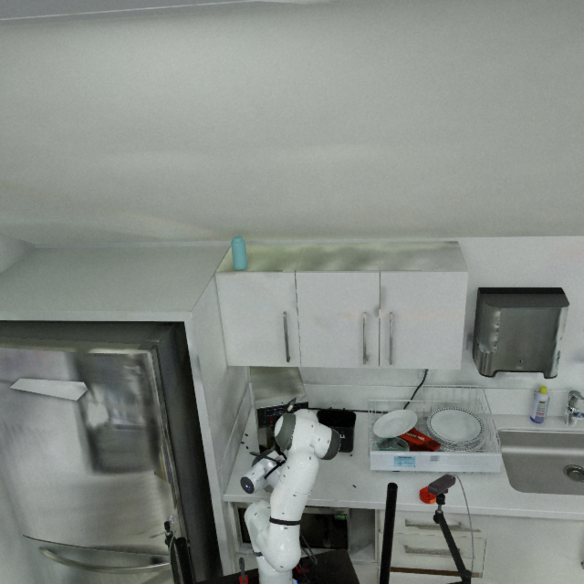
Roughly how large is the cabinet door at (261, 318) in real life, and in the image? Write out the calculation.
Real size ≈ 33.5 cm
Opposite edges: (221, 321), (298, 316)
Size in the image = √((298 − 221)² + (321 − 316)²) = 77 px
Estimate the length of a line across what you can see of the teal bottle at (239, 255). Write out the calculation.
Real size ≈ 14.4 cm
Opposite edges: (237, 235), (241, 270)
Size in the image = √((241 − 237)² + (270 − 235)²) = 35 px
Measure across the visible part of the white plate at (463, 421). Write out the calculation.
Real size ≈ 25.6 cm
Opposite edges: (428, 425), (483, 425)
Size in the image = 483 − 428 = 55 px
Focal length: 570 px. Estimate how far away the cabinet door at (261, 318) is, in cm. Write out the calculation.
Depth = focal length × real size ÷ size in the image = 570 × 33.5 ÷ 77 = 248.0 cm
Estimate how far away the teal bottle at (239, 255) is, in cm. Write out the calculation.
Depth = focal length × real size ÷ size in the image = 570 × 14.4 ÷ 35 = 234.5 cm
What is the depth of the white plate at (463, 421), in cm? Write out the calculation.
Depth = focal length × real size ÷ size in the image = 570 × 25.6 ÷ 55 = 265.3 cm
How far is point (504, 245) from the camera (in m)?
2.498
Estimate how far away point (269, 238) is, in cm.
258.6
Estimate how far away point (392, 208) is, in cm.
201.2
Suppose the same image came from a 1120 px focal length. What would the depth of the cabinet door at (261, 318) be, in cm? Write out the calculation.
Depth = focal length × real size ÷ size in the image = 1120 × 33.5 ÷ 77 = 487.3 cm
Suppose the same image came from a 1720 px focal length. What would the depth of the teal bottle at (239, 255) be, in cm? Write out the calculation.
Depth = focal length × real size ÷ size in the image = 1720 × 14.4 ÷ 35 = 707.7 cm
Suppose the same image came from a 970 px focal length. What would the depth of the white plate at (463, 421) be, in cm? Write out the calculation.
Depth = focal length × real size ÷ size in the image = 970 × 25.6 ÷ 55 = 451.5 cm
